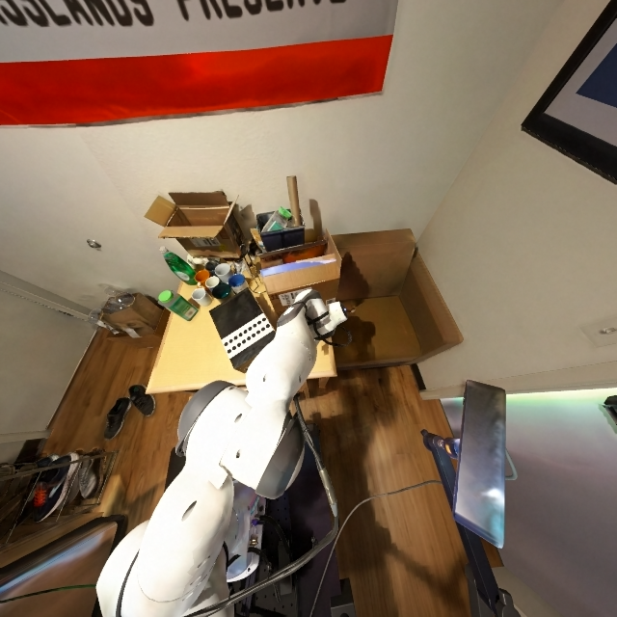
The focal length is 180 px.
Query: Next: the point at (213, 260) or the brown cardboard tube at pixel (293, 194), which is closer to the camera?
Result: the brown cardboard tube at pixel (293, 194)
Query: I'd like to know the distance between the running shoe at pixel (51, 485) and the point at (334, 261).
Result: 80.4 inches
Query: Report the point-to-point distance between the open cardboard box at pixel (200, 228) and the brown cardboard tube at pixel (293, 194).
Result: 19.3 inches
